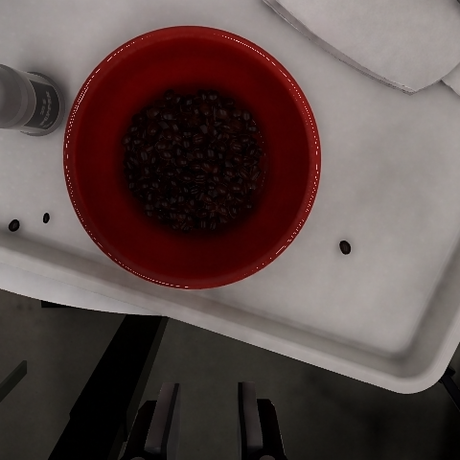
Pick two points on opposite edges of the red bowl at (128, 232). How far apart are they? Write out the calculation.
Physical span ≈ 16.2 cm
Edges: (192, 26), (192, 289)
Apparent span = 289 - 26 = 263 px
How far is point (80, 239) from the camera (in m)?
0.31
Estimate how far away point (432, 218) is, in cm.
30.8
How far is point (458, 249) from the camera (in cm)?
30.9
